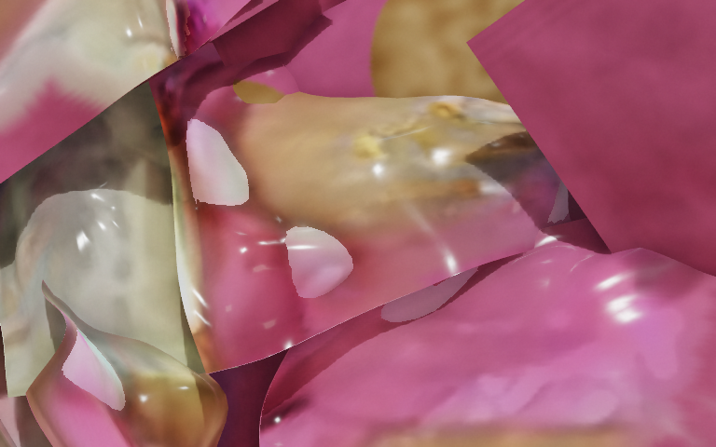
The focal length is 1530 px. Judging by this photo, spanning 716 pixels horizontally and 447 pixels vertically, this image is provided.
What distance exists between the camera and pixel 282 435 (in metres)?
0.32

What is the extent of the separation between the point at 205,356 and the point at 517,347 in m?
0.06

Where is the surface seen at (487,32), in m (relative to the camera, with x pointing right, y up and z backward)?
(0.025, 0.038, -0.300)

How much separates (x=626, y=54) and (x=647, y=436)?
7.4 centimetres

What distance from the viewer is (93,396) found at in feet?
0.95

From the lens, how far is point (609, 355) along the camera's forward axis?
302 mm

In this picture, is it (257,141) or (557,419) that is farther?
(257,141)

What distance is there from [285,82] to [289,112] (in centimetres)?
1.2

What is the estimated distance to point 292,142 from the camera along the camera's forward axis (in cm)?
33.2

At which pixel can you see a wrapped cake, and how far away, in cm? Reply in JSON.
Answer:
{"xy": [461, 191], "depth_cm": 31.7}

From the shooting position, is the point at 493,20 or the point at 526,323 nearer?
the point at 526,323

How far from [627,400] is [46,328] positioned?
0.12 meters

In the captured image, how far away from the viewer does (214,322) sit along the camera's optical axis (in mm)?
308

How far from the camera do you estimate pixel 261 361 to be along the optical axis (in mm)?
330

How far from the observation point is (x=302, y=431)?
0.32 m

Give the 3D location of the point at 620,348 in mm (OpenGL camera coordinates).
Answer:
(52, -25, -302)

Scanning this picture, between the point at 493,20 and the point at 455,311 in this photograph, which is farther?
the point at 493,20

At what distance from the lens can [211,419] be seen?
0.31 m
